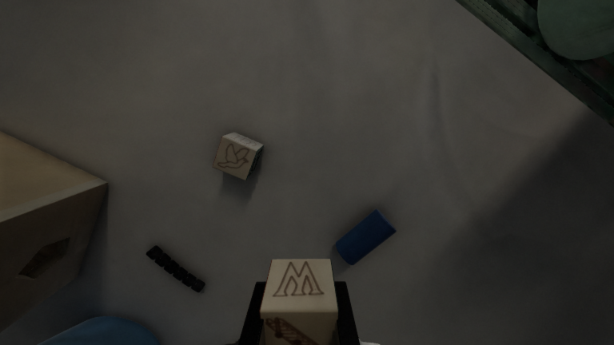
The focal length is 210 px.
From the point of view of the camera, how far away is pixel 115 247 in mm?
238

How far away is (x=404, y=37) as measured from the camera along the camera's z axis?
0.578 feet

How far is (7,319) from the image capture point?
0.186 m

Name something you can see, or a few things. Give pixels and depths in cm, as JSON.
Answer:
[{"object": "blue cylinder block", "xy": [361, 235], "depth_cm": 20.5}, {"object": "wooden letter block", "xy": [286, 309], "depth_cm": 8.0}]

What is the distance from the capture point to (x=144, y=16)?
0.172 meters

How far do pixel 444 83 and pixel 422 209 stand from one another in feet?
0.410

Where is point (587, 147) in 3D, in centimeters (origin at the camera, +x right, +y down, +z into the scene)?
(27.3, -2.5, 20.4)

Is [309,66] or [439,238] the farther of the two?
[439,238]

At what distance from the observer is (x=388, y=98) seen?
0.625 ft

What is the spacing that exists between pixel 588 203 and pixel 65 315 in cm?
62.9

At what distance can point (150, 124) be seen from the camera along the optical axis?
198 mm

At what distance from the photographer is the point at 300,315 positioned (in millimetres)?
80

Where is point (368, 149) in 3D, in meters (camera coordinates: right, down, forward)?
(0.061, -0.022, 0.205)

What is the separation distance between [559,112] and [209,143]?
0.329 meters

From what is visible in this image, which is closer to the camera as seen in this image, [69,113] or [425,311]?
[69,113]

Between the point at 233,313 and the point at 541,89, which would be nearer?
the point at 541,89

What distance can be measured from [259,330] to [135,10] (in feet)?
0.803

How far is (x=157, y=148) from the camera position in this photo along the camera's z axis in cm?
20.5
